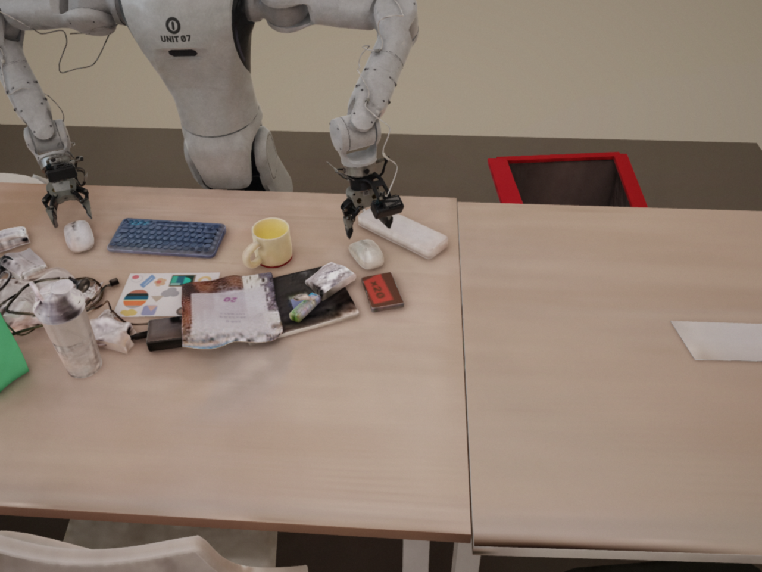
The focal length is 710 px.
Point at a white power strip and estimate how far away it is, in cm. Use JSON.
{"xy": [433, 240], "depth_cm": 177.2}
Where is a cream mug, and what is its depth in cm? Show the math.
Pixel: (277, 252)
Opposite edges: (264, 218), (268, 266)
Apparent size = sqrt((268 - 264)^2 + (266 - 218)^2) = 48 px
Actual size ≈ 11.9 cm
Depth = focal length * actual size / apparent size = 710 * 11.9 / 48 = 176.0 cm
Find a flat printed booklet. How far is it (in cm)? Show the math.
Pixel: (253, 319)
Opposite edges: (182, 317), (277, 305)
Apparent size = sqrt((277 - 182)^2 + (317 - 305)^2) = 96 px
Actual size ≈ 21.2 cm
Depth = focal length * actual size / apparent size = 710 * 21.2 / 96 = 156.8 cm
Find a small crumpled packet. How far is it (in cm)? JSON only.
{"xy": [123, 343], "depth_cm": 152.6}
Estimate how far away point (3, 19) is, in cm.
179.7
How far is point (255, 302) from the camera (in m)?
1.628
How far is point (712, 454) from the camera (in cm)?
131.7
